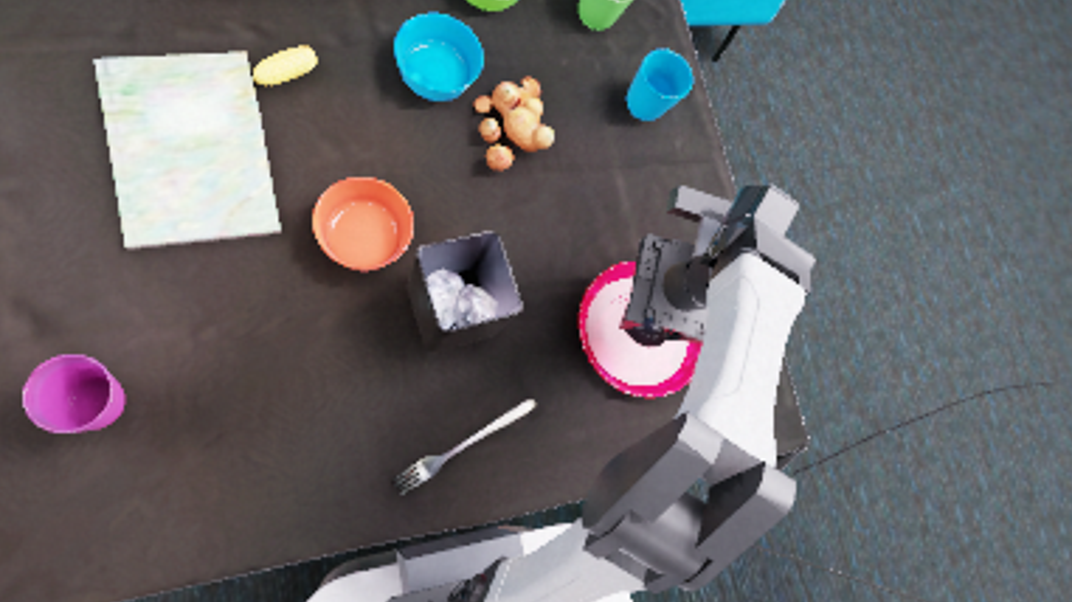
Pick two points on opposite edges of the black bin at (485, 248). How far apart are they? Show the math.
Actual size ~ 12.3 cm
Edge pixels: (447, 239), (477, 339)
Size in the image = sqrt((477 - 447)**2 + (339 - 239)**2) = 104 px
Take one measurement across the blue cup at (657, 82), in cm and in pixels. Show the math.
Actual size ~ 9.8 cm
Edge pixels: (630, 110), (682, 59)
Size in the image = sqrt((682 - 630)**2 + (110 - 59)**2) = 73 px
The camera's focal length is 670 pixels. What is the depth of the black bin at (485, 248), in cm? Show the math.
Depth = focal length * actual size / size in the image = 670 * 12.3 / 104 = 79.2 cm
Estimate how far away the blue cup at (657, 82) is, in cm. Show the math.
Depth = focal length * actual size / size in the image = 670 * 9.8 / 73 = 89.9 cm
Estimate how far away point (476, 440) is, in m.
0.817
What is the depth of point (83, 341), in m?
0.739
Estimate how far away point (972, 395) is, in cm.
174.7
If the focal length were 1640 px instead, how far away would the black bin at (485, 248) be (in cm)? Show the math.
Depth = focal length * actual size / size in the image = 1640 * 12.3 / 104 = 194.0 cm
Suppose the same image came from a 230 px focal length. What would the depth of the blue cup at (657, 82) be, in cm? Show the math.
Depth = focal length * actual size / size in the image = 230 * 9.8 / 73 = 30.9 cm
